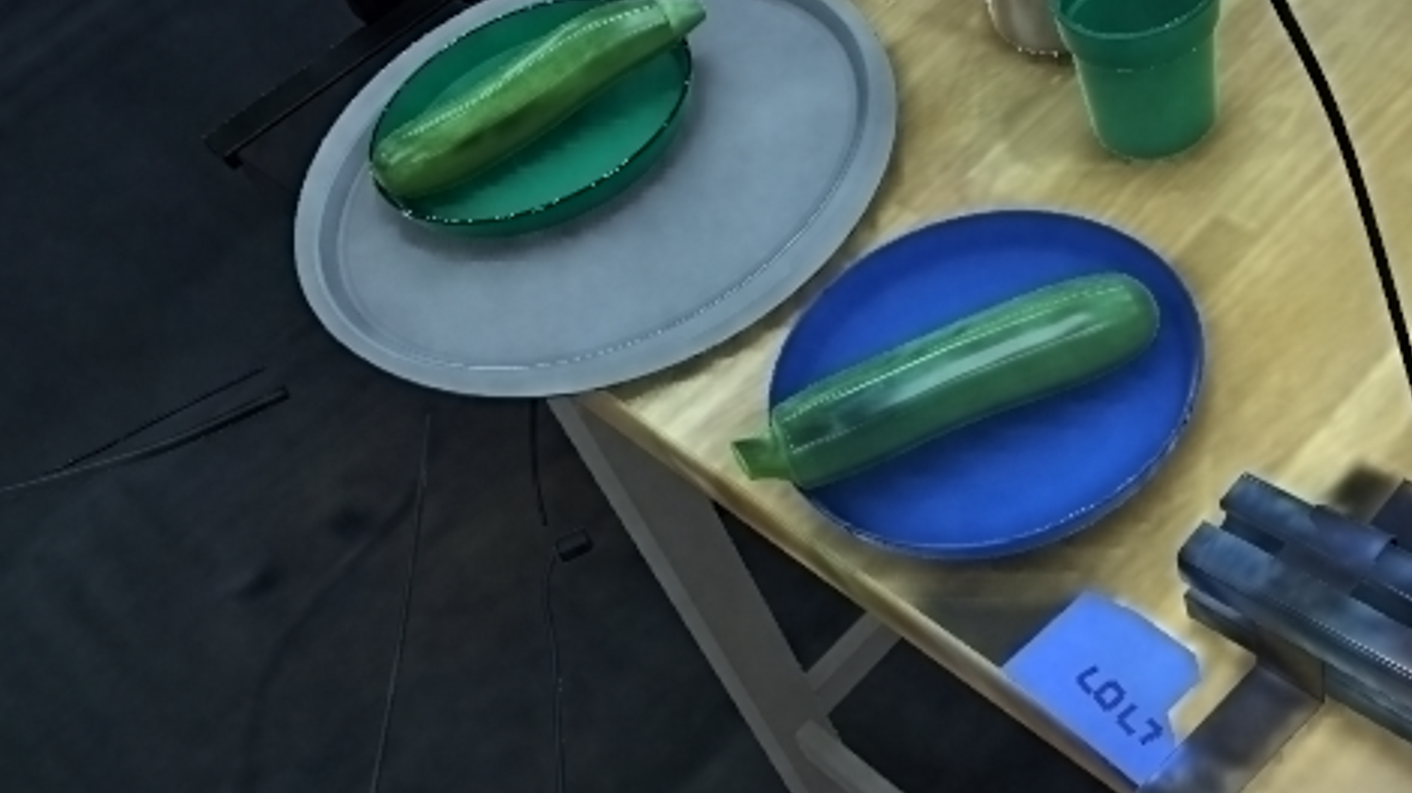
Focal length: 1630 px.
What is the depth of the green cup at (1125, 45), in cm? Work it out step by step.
Actual size ~ 6.7 cm
Edges: (1067, 45), (1216, 45)
Size in the image = 1216 - 1067 = 149 px
Distance = focal length * actual size / size in the image = 1630 * 6.7 / 149 = 73.3 cm
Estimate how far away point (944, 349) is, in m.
0.651
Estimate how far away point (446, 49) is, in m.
0.937
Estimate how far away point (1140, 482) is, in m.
0.630
